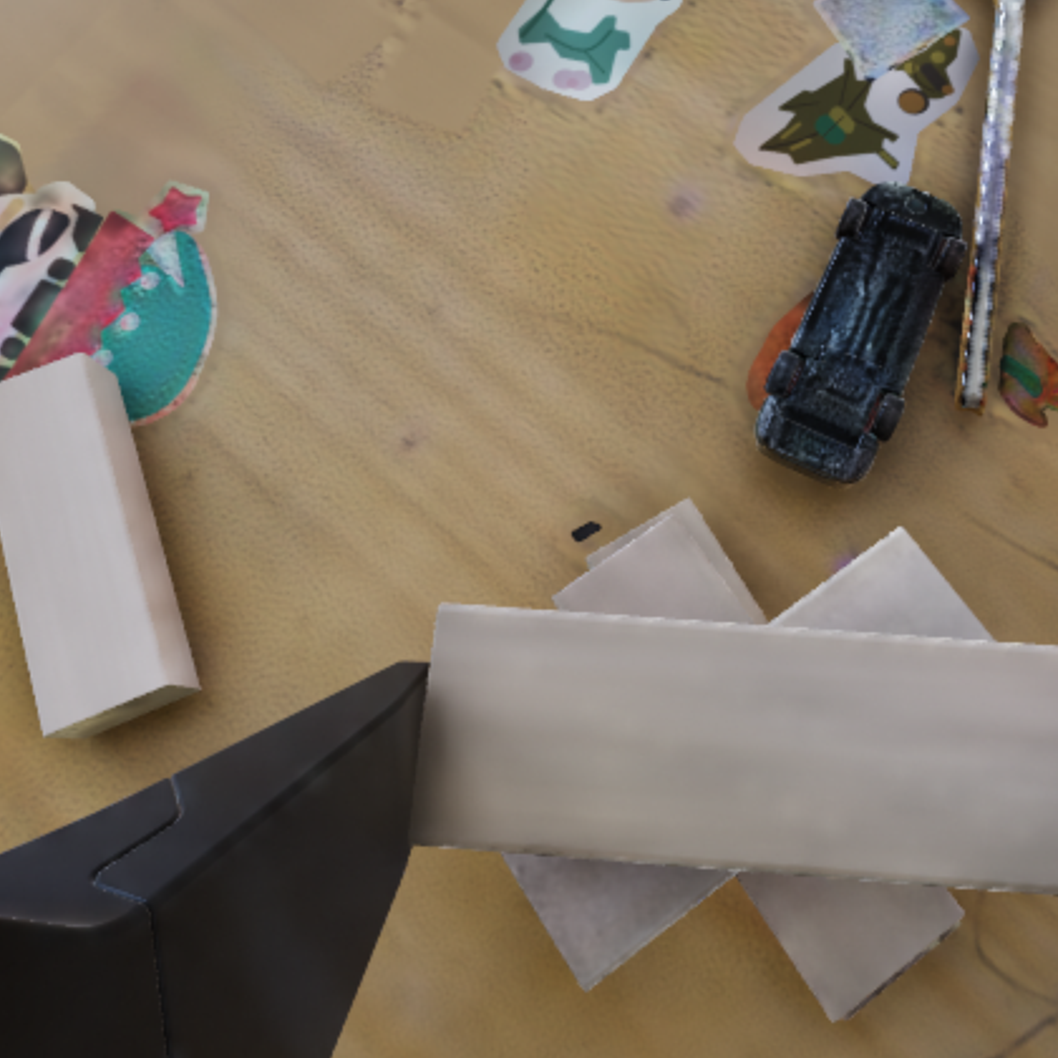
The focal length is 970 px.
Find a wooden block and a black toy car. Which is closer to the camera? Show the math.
Wooden block: at (505, 726), depth: about 10.1 cm
Black toy car: at (837, 348), depth: about 19.9 cm
Comparison: 10.1 < 19.9
Answer: wooden block
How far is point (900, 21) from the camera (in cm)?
24.9
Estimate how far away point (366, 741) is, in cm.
8.6
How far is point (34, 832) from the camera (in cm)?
19.0
